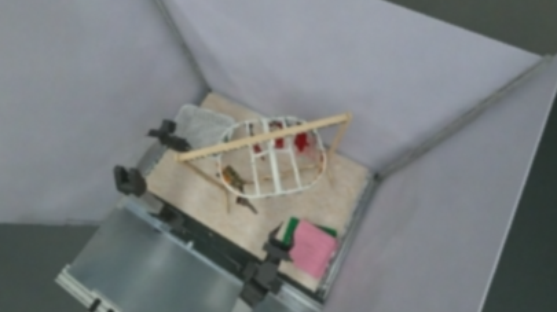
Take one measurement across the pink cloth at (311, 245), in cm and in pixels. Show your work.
Physical span: about 21.9 cm
Edge pixels: (299, 268), (321, 229)
Apparent span = sqrt((321 - 299)^2 + (268 - 229)^2) = 45 px
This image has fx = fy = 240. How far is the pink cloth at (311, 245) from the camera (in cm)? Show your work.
Distance = focal length * physical span / apparent span = 240 * 21.9 / 45 = 116.8 cm
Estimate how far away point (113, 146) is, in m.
1.171
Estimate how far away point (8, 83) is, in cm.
73.0
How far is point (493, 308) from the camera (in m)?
1.768
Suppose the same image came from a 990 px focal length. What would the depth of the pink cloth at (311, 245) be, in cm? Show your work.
Distance = focal length * physical span / apparent span = 990 * 21.9 / 45 = 481.8 cm
